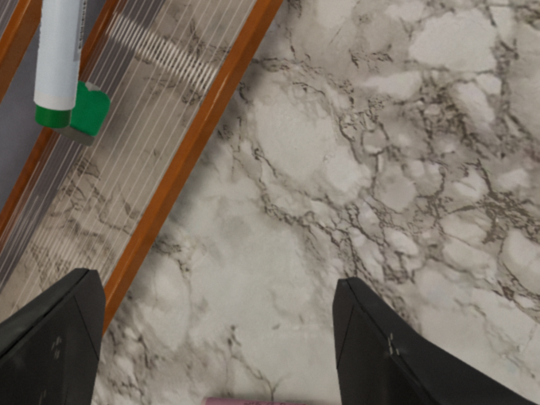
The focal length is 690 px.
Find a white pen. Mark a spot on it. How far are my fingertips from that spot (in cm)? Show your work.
Where the fingertips would meet: at (215, 270), depth ≈ 14.1 cm
White pen: at (54, 95), depth ≈ 17.2 cm
Forward = object depth - fingertip depth = 17.2 - 14.1 = 3.1 cm
Right of the fingertips ≈ -4.1 cm
Down from the fingertips ≈ -4.2 cm
Distance = √(forward² + right² + down²) = √(3.1² + (-4.1)² + (-4.2)²) = 6.6 cm
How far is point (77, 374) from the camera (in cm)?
12.3
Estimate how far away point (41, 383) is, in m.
0.10
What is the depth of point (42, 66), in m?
0.17
